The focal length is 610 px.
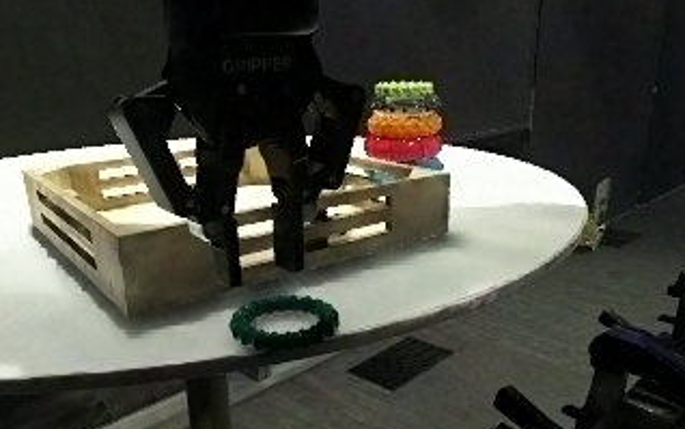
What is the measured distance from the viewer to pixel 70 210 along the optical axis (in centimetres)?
45.1

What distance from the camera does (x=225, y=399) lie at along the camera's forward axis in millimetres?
813

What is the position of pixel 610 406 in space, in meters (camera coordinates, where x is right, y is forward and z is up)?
(0.205, 0.460, -0.147)

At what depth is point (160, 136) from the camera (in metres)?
0.28

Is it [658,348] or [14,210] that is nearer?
[658,348]

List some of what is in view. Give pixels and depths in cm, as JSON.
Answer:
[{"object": "orange ring", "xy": [382, 126], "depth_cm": 72.0}, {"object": "green ring", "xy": [326, 322], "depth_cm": 33.9}]

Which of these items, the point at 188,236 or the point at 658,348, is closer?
the point at 188,236

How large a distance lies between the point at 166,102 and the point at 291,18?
0.07 meters

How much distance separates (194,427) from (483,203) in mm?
493

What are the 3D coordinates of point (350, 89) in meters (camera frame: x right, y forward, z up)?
(0.004, 0.340, 0.067)

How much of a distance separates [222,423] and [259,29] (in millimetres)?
664

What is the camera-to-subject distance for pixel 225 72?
296 millimetres

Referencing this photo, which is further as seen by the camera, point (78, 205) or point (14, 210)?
point (14, 210)

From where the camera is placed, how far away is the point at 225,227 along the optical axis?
12.25 inches

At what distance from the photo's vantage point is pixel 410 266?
0.46 m

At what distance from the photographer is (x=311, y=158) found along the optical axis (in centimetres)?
36.0

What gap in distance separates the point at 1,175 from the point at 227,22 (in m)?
0.74

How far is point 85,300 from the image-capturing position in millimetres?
406
